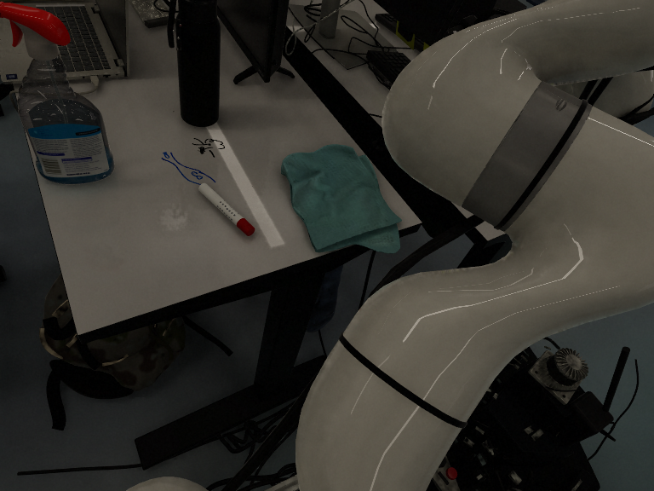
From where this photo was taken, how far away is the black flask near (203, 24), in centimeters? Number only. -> 74.8
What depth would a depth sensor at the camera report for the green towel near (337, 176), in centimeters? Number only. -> 85.0
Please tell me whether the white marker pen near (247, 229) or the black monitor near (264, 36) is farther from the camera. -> black monitor
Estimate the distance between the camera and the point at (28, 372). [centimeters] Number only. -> 127.1
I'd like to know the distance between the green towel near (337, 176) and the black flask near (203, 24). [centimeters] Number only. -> 34.8
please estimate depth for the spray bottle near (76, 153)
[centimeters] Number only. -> 69.2
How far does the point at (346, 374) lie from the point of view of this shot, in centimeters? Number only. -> 27.6
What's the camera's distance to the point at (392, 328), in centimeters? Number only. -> 27.0
